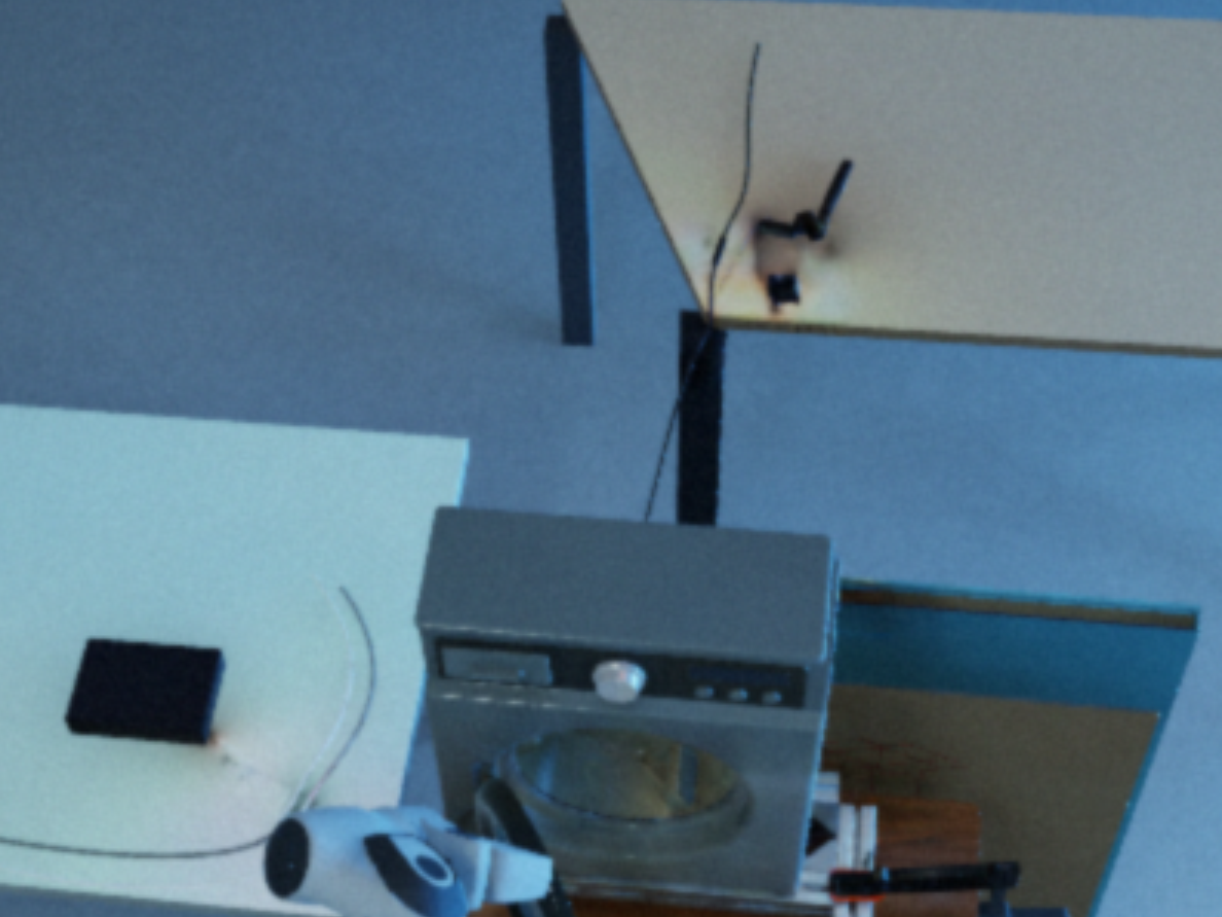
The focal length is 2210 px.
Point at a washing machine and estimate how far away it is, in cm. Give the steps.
Position in the image: (769, 659)
Edge pixels: (426, 679), (826, 716)
Size in pixels = √((826 - 426)² + (716 - 679)²) = 402 px
True size ≈ 38.7 cm
Distance = focal length × true size / size in pixels = 2210 × 38.7 / 402 = 212.8 cm
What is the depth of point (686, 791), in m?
2.353
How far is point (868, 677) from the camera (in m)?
2.542
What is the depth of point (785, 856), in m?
2.316
